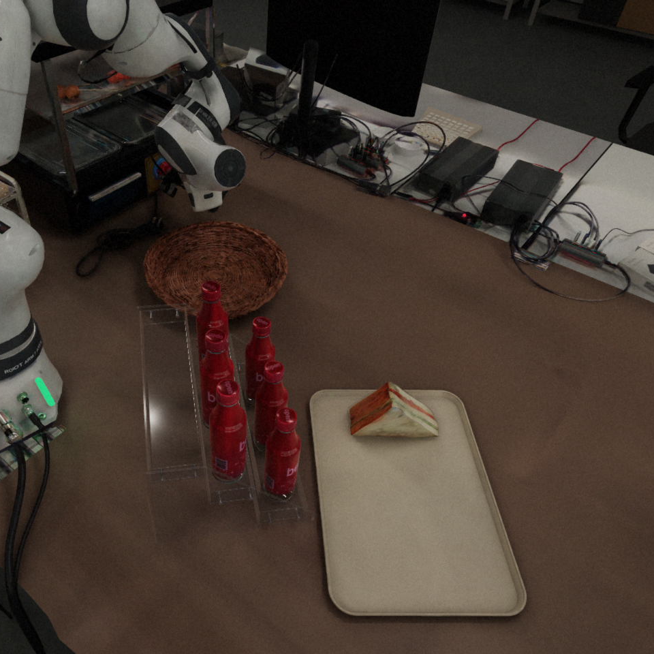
**Distance of the red bottle at [223, 445] from the lens, in metres? Number only.**
0.772

**How wide is the sandwich from the gripper's point of view, in metres? Number only.**
0.138

**depth of the brown basket at [242, 285]
Report lengths in metres. Number only.**
1.240

**Say the depth of the sandwich. Report lengths in metres. Number only.**
0.940

**Measure the sandwich at [375, 416] to the red bottle at [223, 445], straight line. Report lengths in metres. Number only.**
0.289

**I want to know how far the cable at [10, 598] is from the brown basket at [242, 285]. Report lengths in metres. Number only.**
0.702

